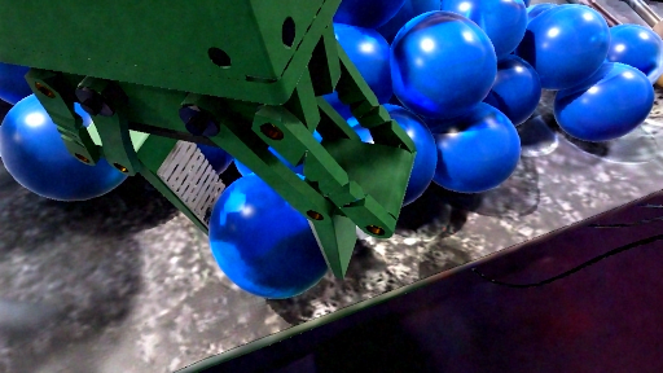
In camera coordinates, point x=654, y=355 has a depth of 98.0 centimetres.
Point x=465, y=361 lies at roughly 91.6 centimetres from the camera.
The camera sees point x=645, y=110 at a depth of 28.0 centimetres.
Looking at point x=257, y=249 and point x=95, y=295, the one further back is point x=95, y=295.
